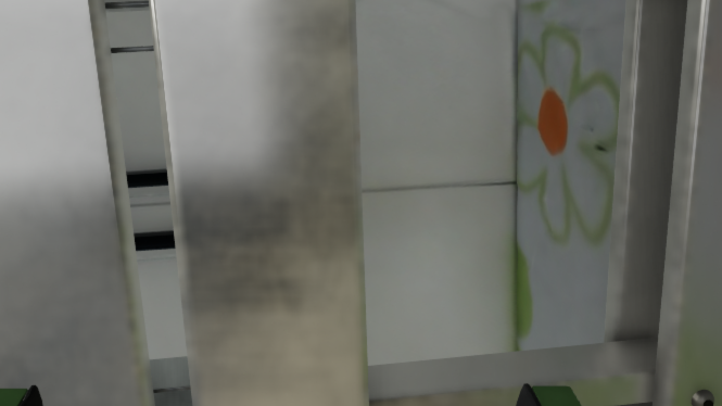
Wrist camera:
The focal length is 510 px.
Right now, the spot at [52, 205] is 0.08 m from the gripper tips.
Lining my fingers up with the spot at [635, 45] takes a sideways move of 0.12 m right.
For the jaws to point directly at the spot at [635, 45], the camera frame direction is up.
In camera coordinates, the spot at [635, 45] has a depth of 0.18 m.
